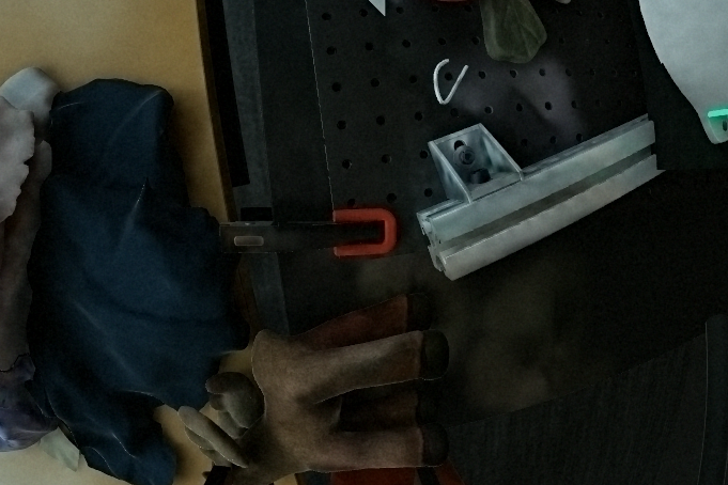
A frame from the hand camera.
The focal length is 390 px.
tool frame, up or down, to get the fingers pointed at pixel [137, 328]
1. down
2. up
2.

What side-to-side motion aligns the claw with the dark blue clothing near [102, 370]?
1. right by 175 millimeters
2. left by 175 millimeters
2.

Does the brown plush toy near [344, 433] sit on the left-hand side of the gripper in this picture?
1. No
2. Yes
1.

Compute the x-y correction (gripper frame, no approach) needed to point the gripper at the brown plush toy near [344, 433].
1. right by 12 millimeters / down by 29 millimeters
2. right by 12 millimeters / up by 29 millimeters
1.

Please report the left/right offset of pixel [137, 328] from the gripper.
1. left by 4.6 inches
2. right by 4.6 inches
1.

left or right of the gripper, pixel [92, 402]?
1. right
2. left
2.

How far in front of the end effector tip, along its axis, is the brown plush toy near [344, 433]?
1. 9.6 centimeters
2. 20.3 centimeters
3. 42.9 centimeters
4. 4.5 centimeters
1.

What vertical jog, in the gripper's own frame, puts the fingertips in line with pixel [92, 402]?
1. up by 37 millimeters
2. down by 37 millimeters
2.

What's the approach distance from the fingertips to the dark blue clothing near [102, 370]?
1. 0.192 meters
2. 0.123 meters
2.

